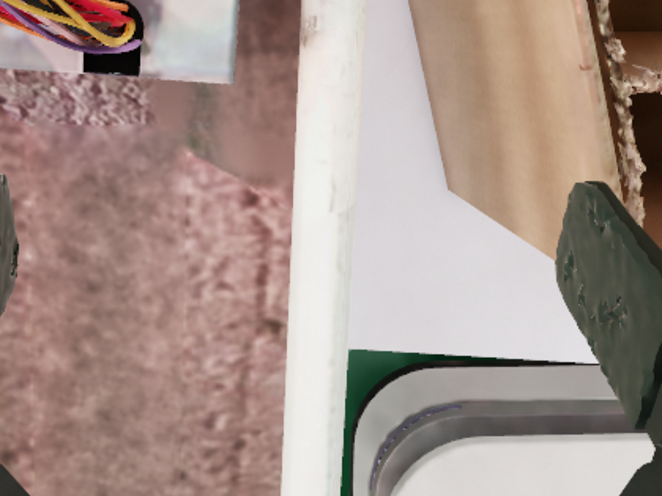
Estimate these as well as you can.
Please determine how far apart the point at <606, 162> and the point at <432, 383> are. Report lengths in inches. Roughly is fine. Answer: Approx. 34 inches
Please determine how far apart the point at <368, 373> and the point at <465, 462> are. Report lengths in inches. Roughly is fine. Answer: Approx. 11 inches
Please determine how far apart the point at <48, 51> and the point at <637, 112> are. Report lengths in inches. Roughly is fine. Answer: Approx. 16 inches
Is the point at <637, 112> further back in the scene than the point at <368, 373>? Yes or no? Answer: No
